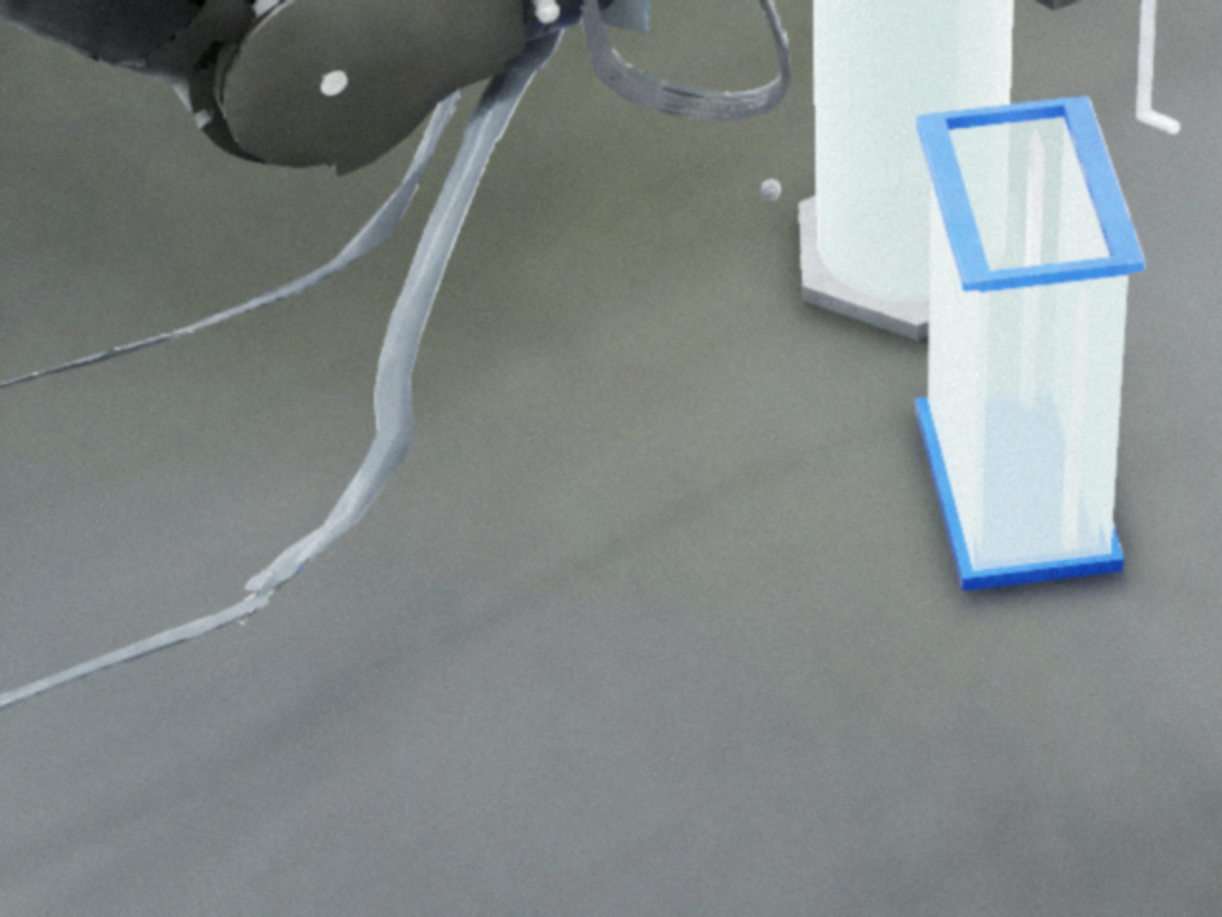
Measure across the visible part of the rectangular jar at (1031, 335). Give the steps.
Real size ~ 12.2 cm
Edges: (1031, 101), (1031, 582)
Size in pixels = 582 - 101 = 481 px
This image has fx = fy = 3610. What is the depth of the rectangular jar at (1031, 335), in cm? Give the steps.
Distance = focal length * real size / size in pixels = 3610 * 12.2 / 481 = 91.6 cm
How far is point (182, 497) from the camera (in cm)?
95.7
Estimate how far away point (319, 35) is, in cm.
72.4
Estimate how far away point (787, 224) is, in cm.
103.0
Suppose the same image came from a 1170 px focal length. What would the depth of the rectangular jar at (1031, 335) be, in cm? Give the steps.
Distance = focal length * real size / size in pixels = 1170 * 12.2 / 481 = 29.7 cm
